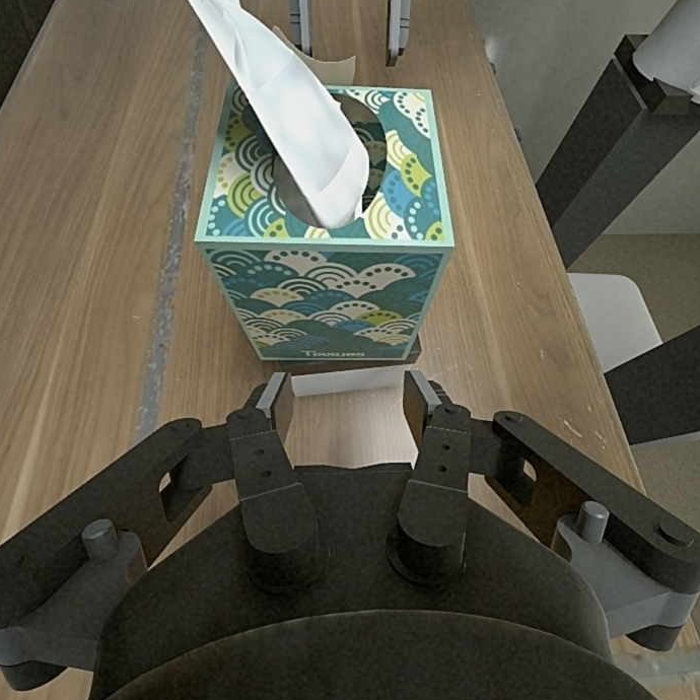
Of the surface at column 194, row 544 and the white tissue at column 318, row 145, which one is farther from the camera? The white tissue at column 318, row 145.
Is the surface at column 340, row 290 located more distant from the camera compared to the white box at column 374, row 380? No
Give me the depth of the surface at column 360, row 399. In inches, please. I'd estimate 13.3 in.
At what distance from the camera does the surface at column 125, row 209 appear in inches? 17.2 in.
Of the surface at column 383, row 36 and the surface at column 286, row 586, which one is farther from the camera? That would be the surface at column 383, row 36.
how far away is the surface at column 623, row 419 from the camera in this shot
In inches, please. I'd estimate 23.9 in.
